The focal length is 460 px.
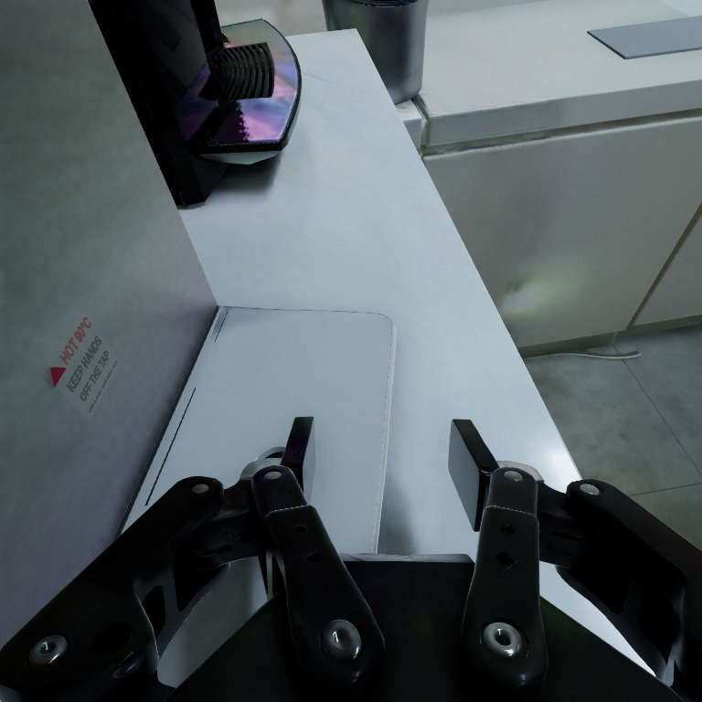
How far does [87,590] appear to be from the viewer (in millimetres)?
86

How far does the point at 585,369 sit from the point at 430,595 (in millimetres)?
1331

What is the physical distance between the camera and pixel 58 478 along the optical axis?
0.15 m

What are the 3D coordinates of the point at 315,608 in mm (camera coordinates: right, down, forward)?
(-6, 43, 77)

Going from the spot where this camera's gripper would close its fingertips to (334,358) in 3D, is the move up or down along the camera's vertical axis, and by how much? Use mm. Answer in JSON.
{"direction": "up", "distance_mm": 29}

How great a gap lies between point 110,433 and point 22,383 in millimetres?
45

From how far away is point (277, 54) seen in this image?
430 mm

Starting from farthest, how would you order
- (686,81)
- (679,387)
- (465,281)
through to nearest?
1. (679,387)
2. (686,81)
3. (465,281)

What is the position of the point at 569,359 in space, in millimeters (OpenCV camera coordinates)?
(614, 24, 1286)

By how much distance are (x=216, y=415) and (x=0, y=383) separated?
0.09 m

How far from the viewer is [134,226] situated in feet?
0.57

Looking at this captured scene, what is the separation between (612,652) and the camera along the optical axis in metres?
0.08

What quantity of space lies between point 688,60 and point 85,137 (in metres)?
0.98

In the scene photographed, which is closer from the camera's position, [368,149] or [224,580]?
[224,580]

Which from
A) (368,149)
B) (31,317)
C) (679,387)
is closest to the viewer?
(31,317)

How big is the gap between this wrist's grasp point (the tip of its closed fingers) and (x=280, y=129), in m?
0.26

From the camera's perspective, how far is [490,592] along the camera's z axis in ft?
0.27

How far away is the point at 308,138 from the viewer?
1.358 ft

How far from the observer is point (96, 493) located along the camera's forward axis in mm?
164

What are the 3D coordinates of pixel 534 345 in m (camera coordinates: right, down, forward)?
(0.501, -0.014, 1.252)

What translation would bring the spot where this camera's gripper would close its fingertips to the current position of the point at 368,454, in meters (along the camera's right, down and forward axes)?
(-0.004, 0.011, 0.017)

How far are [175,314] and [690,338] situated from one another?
151.6 cm

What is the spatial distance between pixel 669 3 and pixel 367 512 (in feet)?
4.20

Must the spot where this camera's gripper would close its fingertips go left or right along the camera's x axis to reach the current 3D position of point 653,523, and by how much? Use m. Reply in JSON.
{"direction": "right", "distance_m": 0.058}

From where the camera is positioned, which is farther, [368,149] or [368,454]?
[368,149]

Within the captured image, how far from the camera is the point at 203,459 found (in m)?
0.19

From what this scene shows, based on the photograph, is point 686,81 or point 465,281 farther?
point 686,81
